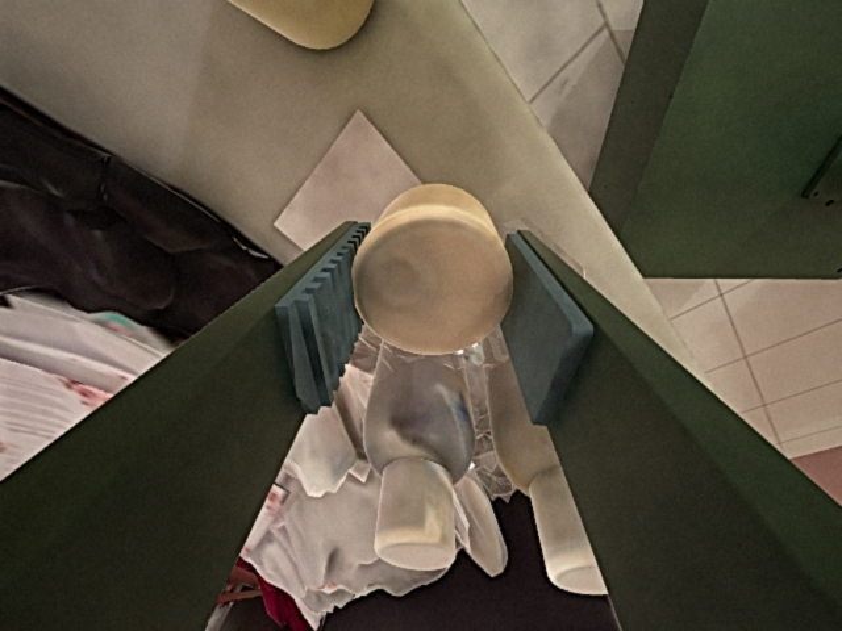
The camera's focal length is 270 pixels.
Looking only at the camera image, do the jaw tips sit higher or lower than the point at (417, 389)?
higher
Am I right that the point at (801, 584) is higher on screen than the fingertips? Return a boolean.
false
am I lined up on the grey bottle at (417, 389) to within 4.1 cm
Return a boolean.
false
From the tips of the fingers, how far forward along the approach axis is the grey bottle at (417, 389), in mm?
11 mm
